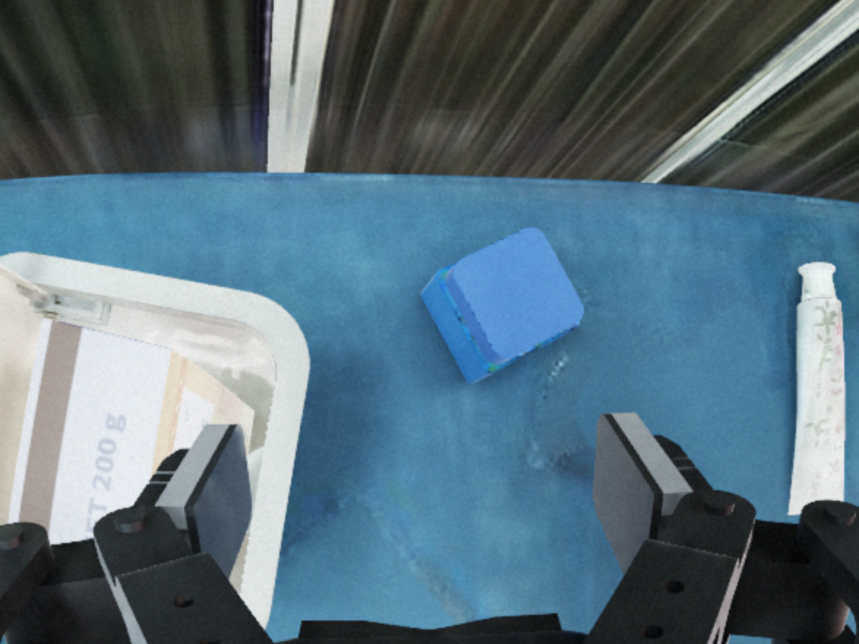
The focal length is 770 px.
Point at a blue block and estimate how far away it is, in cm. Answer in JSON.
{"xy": [505, 275], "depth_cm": 40.9}
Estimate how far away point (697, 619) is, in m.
0.07
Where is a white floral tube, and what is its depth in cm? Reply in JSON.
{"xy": [809, 442], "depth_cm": 48.5}
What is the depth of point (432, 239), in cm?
47.0
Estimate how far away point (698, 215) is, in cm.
51.1
